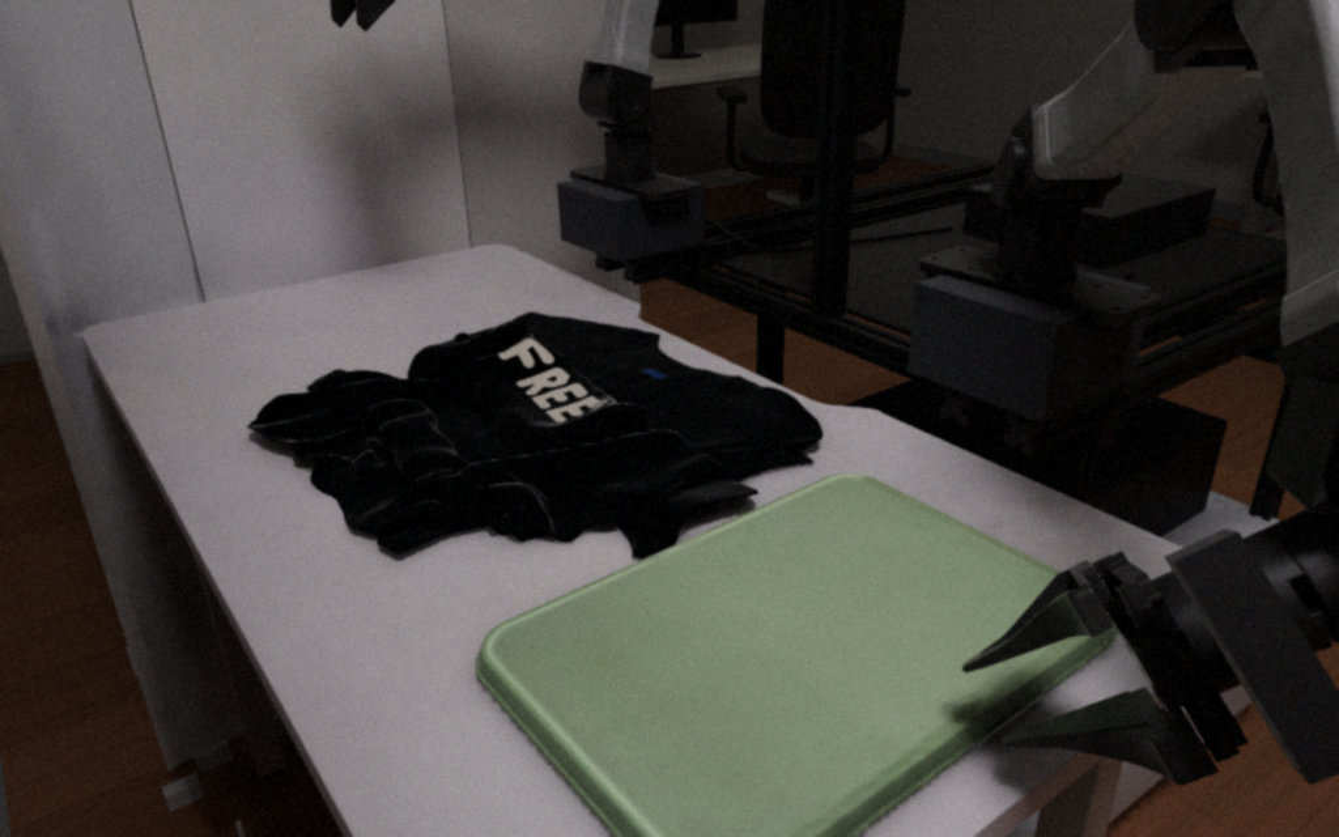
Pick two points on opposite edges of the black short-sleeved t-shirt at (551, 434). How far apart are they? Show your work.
Real span ≈ 53.2 cm
Edges: (248, 428), (819, 440)
Span in pixels = √((819 − 248)² + (440 − 428)²) = 571 px
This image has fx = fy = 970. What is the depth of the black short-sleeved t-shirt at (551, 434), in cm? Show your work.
Distance from the camera = focal length × real span / span in pixels = 970 × 53.2 / 571 = 90.4 cm
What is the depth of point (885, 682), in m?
0.581
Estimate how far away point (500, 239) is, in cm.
157.1
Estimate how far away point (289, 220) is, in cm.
134.6
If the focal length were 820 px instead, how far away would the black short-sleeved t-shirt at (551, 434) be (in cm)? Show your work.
Distance from the camera = focal length × real span / span in pixels = 820 × 53.2 / 571 = 76.4 cm
